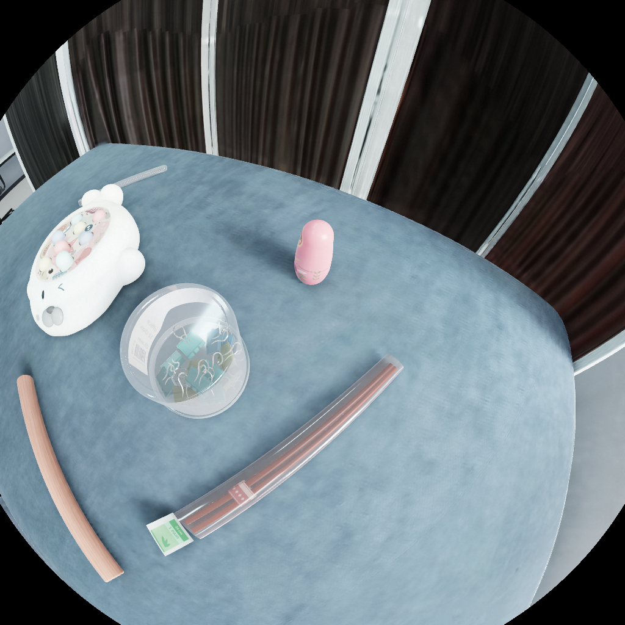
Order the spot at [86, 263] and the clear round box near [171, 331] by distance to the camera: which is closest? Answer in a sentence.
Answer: That's the clear round box near [171, 331].
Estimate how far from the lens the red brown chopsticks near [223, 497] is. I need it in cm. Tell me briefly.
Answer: 15.4 cm, roughly.
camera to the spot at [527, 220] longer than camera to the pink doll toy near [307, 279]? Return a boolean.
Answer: True
